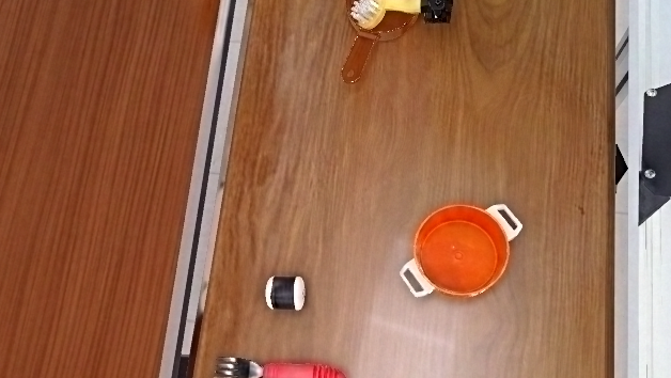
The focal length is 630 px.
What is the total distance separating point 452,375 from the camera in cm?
60.3

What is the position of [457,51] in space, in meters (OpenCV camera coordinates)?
(0.131, -0.149, 0.694)

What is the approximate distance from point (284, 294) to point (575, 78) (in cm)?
37.1

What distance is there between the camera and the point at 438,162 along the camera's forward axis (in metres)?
0.662

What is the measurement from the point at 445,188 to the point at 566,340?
0.182 meters

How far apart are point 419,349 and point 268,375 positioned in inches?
5.85

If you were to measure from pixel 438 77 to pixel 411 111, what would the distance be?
1.89 inches

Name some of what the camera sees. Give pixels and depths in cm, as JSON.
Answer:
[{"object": "red handled fork", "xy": [247, 367], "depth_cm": 62.6}, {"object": "yellow brush", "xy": [373, 6], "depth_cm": 69.1}, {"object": "orange container", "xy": [465, 250], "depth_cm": 63.1}]

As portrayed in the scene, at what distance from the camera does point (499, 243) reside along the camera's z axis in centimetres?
61.4

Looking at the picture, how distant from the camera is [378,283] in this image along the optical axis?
63.5 centimetres

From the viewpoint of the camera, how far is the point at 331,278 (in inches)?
25.30

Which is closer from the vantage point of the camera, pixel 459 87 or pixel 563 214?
pixel 563 214

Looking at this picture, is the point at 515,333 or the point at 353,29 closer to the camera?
the point at 515,333

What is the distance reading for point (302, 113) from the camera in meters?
0.698

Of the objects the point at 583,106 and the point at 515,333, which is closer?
the point at 515,333

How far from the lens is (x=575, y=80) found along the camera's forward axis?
0.668 meters

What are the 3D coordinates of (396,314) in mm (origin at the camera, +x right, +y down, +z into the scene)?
(60, 124, 624)

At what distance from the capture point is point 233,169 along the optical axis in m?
0.690
